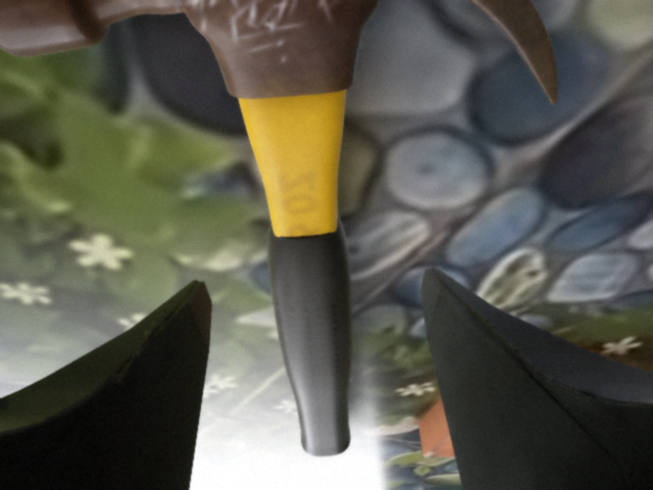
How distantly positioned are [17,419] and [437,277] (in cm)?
9.4

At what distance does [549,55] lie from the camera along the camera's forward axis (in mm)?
132

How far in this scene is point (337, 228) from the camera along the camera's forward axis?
0.189 meters

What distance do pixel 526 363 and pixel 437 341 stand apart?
0.175 ft

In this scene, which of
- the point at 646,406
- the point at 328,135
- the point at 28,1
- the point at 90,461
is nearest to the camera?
the point at 646,406

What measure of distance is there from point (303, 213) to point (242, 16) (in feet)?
0.235

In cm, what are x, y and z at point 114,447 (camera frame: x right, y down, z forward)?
(-3.2, 3.1, 8.6)

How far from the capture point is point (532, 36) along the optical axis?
0.128 metres

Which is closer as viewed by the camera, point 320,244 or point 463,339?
point 463,339

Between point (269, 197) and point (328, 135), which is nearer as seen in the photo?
point (328, 135)

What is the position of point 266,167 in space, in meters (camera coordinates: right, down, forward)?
(-0.017, -0.022, 0.161)

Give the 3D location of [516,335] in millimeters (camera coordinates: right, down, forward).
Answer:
(32, 15, 95)

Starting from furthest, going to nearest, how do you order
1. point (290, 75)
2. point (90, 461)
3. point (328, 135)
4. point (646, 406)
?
point (328, 135)
point (290, 75)
point (90, 461)
point (646, 406)

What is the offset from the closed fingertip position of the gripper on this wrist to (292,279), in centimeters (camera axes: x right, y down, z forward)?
(-0.9, 0.6, 5.6)

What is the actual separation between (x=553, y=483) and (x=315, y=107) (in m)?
0.101

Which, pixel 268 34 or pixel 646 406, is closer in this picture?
pixel 646 406

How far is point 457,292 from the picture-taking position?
0.121m

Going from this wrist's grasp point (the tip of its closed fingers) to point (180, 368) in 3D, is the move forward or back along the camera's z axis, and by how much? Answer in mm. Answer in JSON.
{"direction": "back", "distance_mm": 23}

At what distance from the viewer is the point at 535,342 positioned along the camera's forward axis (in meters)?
0.091

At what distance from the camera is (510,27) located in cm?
12.5

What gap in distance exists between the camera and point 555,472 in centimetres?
7.5

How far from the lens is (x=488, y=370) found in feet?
0.324

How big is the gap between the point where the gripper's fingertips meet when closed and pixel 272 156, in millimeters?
35

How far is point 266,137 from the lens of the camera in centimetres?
15.1

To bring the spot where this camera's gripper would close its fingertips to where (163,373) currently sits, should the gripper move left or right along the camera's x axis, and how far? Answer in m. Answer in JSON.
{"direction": "left", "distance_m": 0.028}

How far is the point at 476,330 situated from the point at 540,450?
0.090 feet
